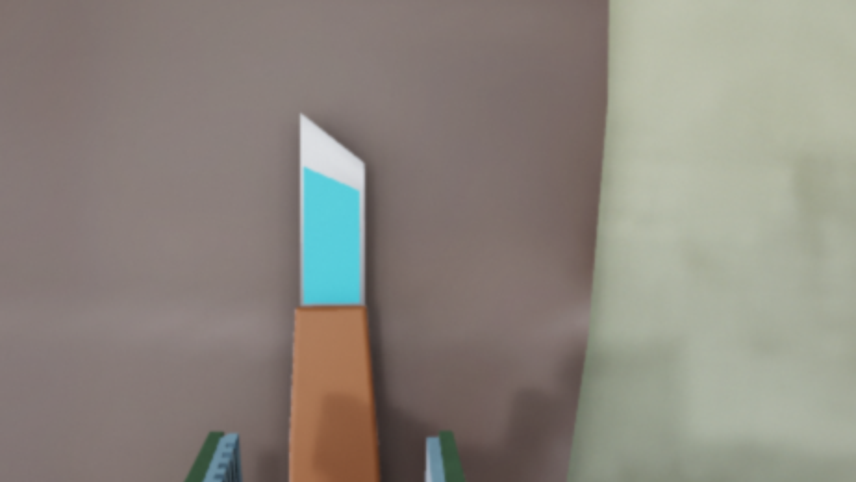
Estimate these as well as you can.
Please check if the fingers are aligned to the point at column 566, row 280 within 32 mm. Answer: nope
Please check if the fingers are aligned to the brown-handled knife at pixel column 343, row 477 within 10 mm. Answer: nope
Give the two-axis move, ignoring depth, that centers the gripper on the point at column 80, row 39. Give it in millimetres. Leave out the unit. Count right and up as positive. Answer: (-87, 103)
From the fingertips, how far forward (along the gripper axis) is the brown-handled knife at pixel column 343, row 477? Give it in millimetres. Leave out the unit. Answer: 35
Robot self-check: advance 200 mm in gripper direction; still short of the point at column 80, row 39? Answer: nope
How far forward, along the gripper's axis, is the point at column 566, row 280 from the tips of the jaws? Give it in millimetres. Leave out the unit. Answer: 64
